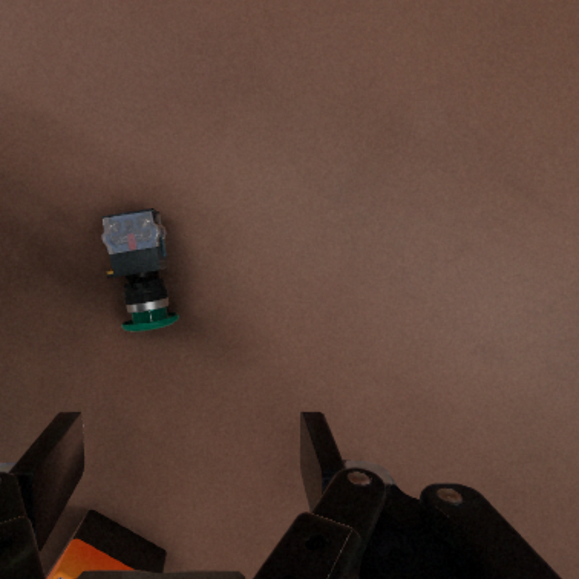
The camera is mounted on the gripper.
the green button at [121, 238] observed depth: 11.0in
the point at [271, 144] depth: 12.2in
the point at [184, 22] depth estimate: 11.5in
the green button at [121, 238] / the point at [547, 39] distance: 12.4in
range the point at [268, 72] to the point at [184, 22]: 2.5in
lens-to-point at [147, 391] distance: 13.0in
